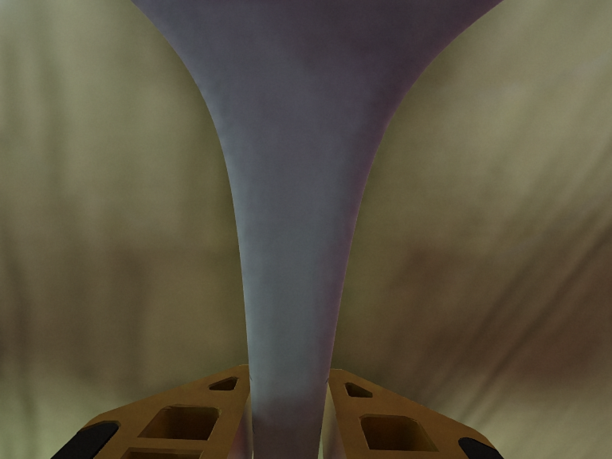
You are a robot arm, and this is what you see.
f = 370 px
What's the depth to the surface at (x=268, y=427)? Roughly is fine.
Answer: Approximately 7 cm.
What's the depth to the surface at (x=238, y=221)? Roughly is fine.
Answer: Approximately 4 cm.
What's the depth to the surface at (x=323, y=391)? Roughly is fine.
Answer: Approximately 6 cm.
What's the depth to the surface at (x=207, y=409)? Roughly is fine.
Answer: Approximately 7 cm.
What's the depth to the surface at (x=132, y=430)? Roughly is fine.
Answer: Approximately 6 cm.
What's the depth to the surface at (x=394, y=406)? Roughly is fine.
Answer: Approximately 7 cm.
